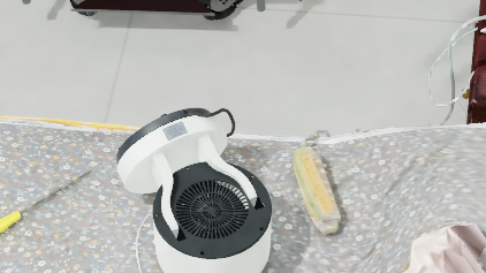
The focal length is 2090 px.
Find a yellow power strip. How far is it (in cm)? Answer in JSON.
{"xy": [311, 169], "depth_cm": 375.5}
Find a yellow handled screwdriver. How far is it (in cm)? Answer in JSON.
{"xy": [10, 220], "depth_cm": 370.6}
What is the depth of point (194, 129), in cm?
361.2
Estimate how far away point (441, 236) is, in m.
3.457
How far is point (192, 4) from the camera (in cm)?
465.1
